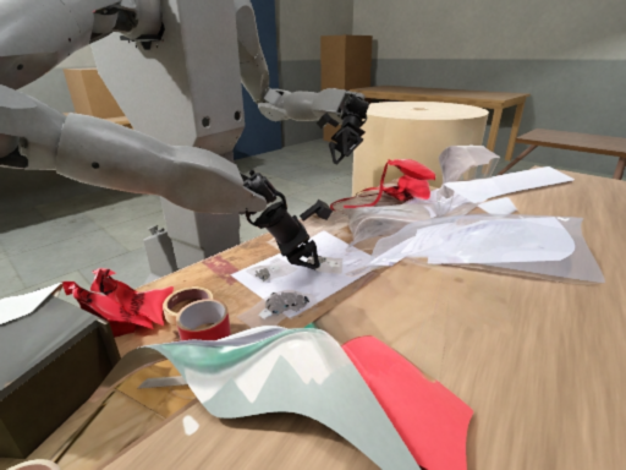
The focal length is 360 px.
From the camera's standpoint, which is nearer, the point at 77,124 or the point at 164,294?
the point at 77,124

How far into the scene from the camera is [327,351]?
380mm

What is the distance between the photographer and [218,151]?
106.0cm

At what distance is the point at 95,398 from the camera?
407 mm

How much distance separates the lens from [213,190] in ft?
2.07

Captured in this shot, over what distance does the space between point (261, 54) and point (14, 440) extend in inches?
46.61

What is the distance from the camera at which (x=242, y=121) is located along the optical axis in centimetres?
104.9

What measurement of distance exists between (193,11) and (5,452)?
878 mm

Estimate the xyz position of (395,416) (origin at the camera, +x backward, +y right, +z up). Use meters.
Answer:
(-0.328, 0.075, -0.164)

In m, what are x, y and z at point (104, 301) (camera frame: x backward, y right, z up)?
(-0.690, -0.397, -0.127)

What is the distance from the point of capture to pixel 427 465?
291 mm

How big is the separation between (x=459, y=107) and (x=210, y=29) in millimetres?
1591

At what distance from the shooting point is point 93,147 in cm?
53.5

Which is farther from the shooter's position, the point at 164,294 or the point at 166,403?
the point at 164,294

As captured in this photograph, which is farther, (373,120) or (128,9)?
(373,120)

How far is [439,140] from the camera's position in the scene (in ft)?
5.61

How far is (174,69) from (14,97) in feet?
1.47

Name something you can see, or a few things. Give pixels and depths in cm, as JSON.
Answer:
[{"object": "loose sheet", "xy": [481, 190], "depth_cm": 86.0}, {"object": "clear plastic bag", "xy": [560, 245], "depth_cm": 56.3}]
